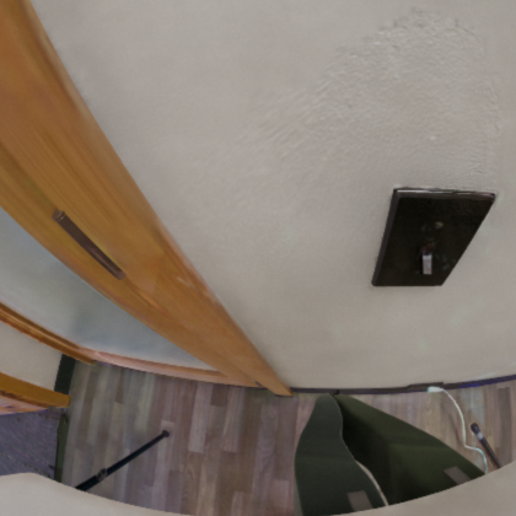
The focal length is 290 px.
<question>Tool tip moves 13 centimeters along its heading. Still short of point (113, 288) afterwards? (yes/no)</question>
<answer>yes</answer>
<question>Is point (121, 283) found on the right side of the jaws from the camera's view? (yes/no)</question>
<answer>no</answer>
<question>Looking at the image, is point (113, 288) situated on the gripper's left or right?</question>
<answer>left</answer>
<question>Given the gripper's current pointing direction, how far ahead of the fingertips is point (121, 283), in cm? Digits only.</question>
<answer>16</answer>
